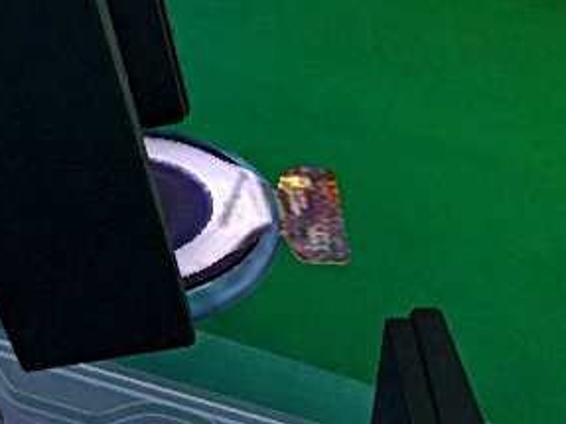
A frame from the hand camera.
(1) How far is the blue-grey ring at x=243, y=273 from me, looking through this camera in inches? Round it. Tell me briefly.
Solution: About 7 in from the camera.
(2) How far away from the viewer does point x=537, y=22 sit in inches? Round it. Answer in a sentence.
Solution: Its depth is about 19 in.
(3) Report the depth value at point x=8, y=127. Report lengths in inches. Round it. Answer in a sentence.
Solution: I'd estimate 5 in.
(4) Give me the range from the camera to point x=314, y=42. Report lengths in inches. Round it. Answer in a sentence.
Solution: I'd estimate 18 in.
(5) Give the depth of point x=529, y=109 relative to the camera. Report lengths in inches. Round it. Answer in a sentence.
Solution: It's 18 in away.
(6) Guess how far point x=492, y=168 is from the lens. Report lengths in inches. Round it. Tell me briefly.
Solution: About 17 in.
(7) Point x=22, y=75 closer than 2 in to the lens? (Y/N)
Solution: N
